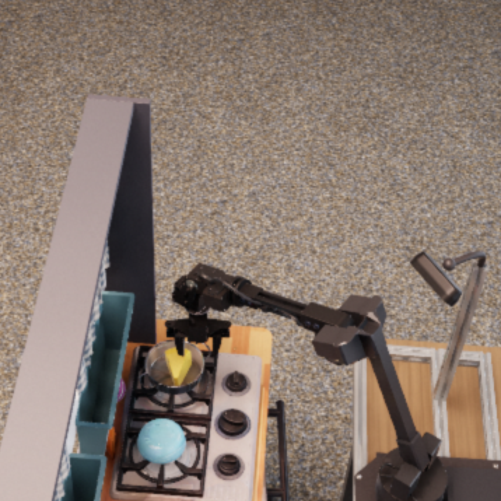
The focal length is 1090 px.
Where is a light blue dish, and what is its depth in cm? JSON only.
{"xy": [165, 433], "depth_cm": 167.9}
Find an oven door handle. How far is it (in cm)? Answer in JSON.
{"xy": [283, 484], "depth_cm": 176.1}
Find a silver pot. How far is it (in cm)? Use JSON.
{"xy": [192, 379], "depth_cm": 177.9}
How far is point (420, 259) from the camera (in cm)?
151.6
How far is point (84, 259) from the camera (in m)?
1.276
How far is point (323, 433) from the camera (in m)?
2.399
